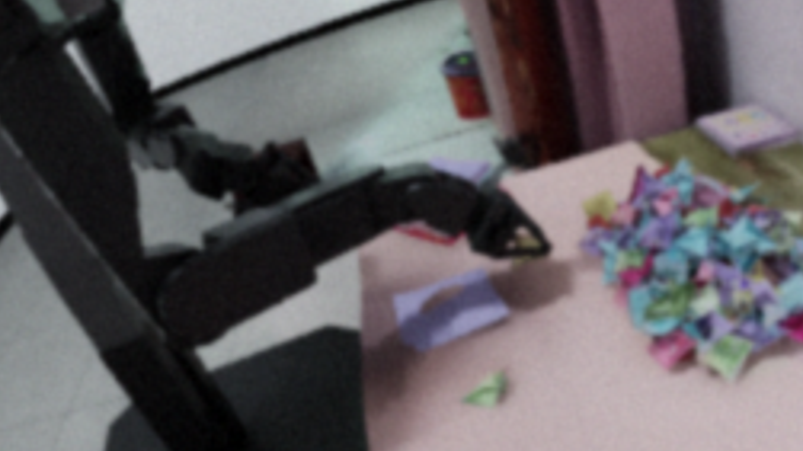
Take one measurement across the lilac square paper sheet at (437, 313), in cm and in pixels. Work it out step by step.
Actual span ≈ 13.9 cm
Opposite edges: (400, 325), (498, 294)
Apparent span = sqrt((498 - 400)^2 + (325 - 294)^2) = 103 px
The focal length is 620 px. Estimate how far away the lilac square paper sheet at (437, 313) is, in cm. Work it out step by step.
Distance from the camera = focal length * actual span / apparent span = 620 * 13.9 / 103 = 83.7 cm
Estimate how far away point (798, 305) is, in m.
0.593
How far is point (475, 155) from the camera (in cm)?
237.5
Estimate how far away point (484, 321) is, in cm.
78.2
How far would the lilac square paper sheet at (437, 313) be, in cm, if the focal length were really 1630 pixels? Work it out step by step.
Distance from the camera = focal length * actual span / apparent span = 1630 * 13.9 / 103 = 220.0 cm
